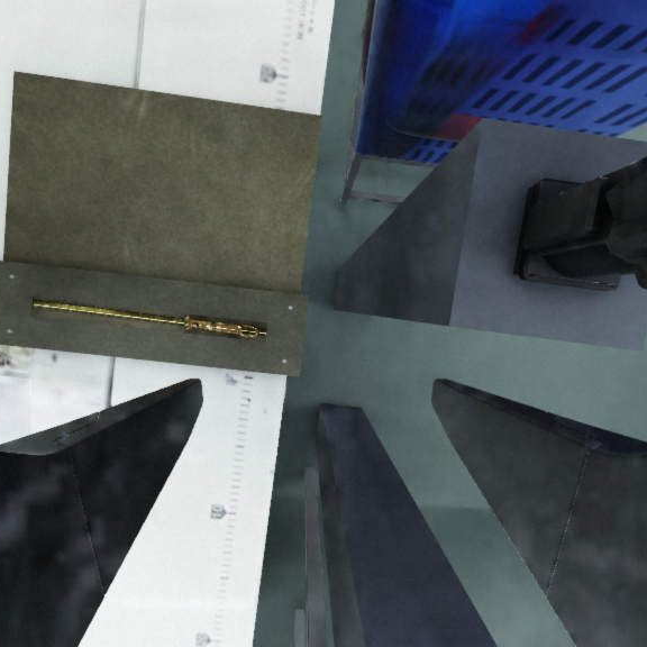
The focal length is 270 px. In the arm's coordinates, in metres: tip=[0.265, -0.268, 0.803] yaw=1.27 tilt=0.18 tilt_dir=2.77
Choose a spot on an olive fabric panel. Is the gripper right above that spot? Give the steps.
Olive fabric panel: pixel (210, 174)
Going straight down, the gripper lands at: (304, 315)
Offset right in the image ≈ -0.065 m
Offset up in the image ≈ 0.118 m
Image right, in the arm's axes = (cos(yaw), sin(yaw)) = (cos(1.27), sin(1.27)) = (0.296, 0.955)
Image up, in the arm's axes = (-sin(yaw), cos(yaw)) = (-0.955, 0.296)
Move = offset right × image right + offset up × image up = -0.065 × (0.296, 0.955) + 0.118 × (-0.955, 0.296) = (-0.132, -0.027) m
Goal = tip + move = (0.265, -0.268) + (-0.132, -0.027) = (0.133, -0.295) m
Distance to move = √((-0.132)² + (-0.027)²) = 0.135 m
Lined up (within 0.02 m)? 0.135 ≥ 0.02, so no
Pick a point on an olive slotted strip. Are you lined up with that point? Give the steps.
Olive slotted strip: pixel (63, 282)
Going straight down, the gripper lands at: (304, 315)
Offset right in the image ≈ -0.162 m
Offset up in the image ≈ 0.048 m
Image right, in the arm's axes = (cos(yaw), sin(yaw)) = (cos(1.27), sin(1.27)) = (0.296, 0.955)
Image up, in the arm's axes = (-sin(yaw), cos(yaw)) = (-0.955, 0.296)
Move = offset right × image right + offset up × image up = -0.162 × (0.296, 0.955) + 0.048 × (-0.955, 0.296) = (-0.094, -0.141) m
Goal = tip + move = (0.265, -0.268) + (-0.094, -0.141) = (0.171, -0.409) m
Distance to move = √((-0.094)² + (-0.141)²) = 0.169 m
Lined up (within 0.02 m)? 0.169 ≥ 0.02, so no
